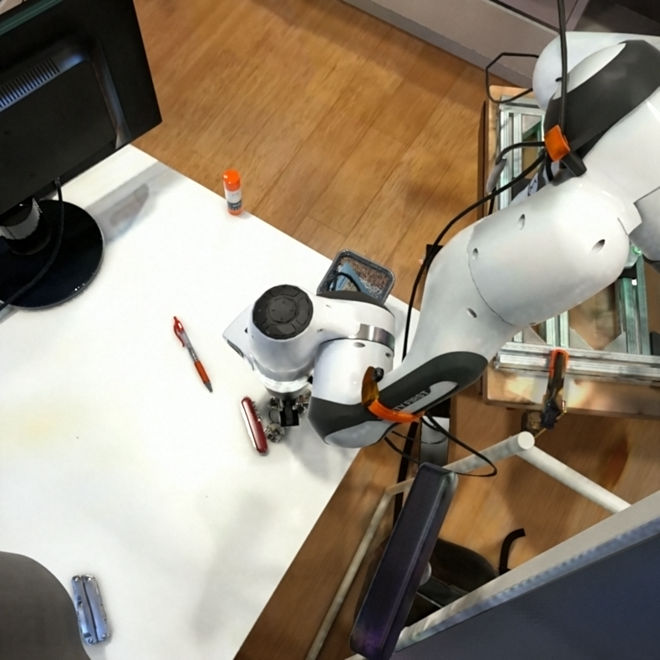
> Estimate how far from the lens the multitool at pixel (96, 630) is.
999 mm
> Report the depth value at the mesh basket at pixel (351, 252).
1111 mm
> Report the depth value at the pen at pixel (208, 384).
1141 mm
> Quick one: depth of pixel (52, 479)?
1084 mm
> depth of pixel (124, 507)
1076 mm
